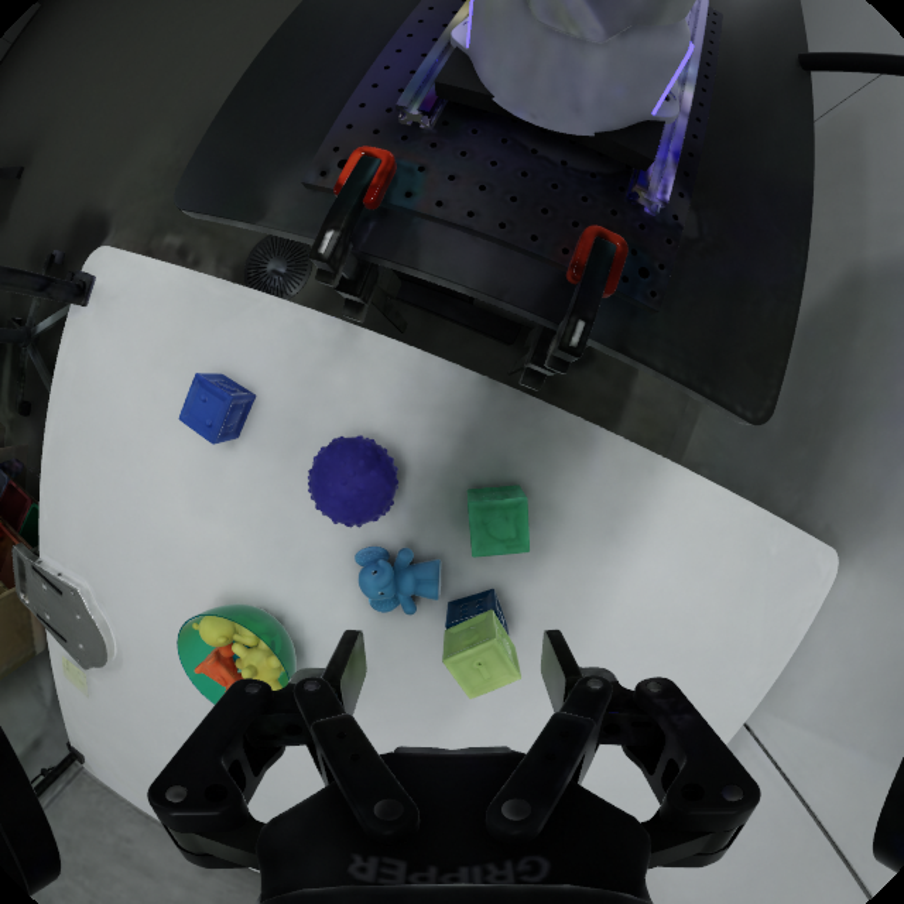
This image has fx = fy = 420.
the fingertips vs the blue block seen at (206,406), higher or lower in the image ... Lower
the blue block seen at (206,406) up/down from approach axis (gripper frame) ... Up 10.5 centimeters
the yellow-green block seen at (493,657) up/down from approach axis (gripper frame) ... Down 11.8 centimeters
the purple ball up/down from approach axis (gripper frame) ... Up 4.4 centimeters
